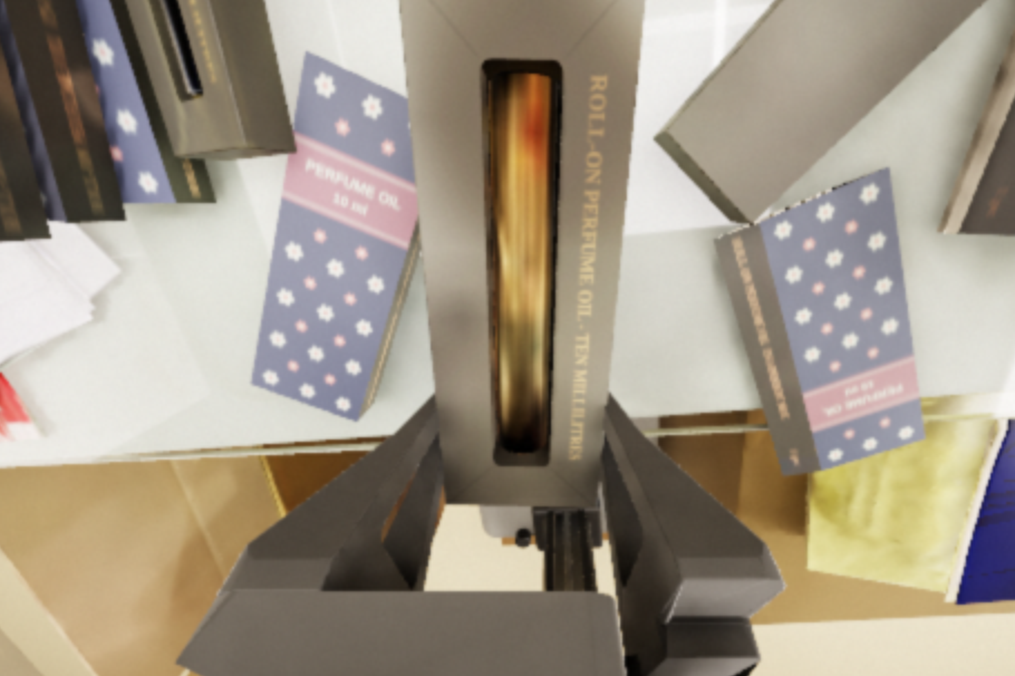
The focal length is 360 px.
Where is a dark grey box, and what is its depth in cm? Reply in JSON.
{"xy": [835, 81], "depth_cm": 14.5}
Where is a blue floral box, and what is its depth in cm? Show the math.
Pixel: (313, 346)
Edges: (320, 407), (374, 83)
Apparent size = sqrt((374 - 320)^2 + (407 - 83)^2) = 328 px
True size ≈ 16.2 cm
Depth = focal length * true size / apparent size = 360 * 16.2 / 328 = 17.8 cm
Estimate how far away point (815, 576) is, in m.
0.614
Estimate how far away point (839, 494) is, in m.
0.420
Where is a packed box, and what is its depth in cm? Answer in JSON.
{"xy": [52, 132], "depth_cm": 13.6}
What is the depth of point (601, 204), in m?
0.100
